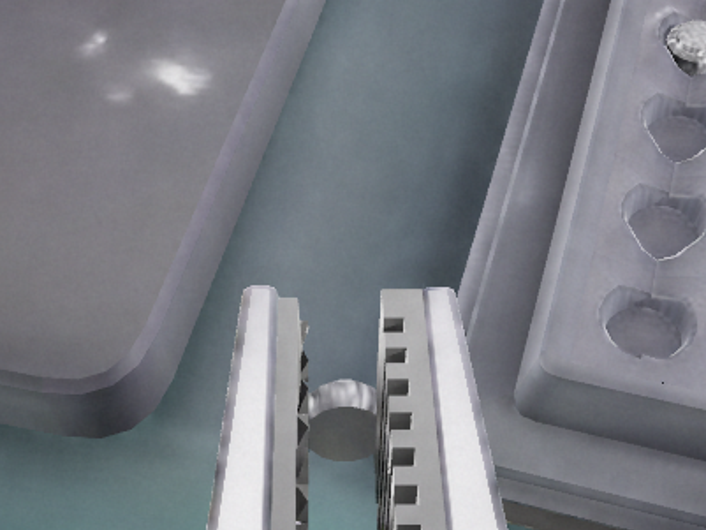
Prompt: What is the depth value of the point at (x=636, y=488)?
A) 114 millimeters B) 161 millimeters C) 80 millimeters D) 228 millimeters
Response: B

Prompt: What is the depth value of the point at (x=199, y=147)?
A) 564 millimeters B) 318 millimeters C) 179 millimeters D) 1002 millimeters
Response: C

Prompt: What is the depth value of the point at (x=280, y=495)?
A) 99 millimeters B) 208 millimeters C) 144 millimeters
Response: A

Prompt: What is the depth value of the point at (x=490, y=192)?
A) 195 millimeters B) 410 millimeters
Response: A

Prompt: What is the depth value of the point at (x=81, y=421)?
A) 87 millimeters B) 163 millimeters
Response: B

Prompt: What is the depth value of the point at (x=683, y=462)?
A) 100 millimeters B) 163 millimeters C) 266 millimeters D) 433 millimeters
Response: B

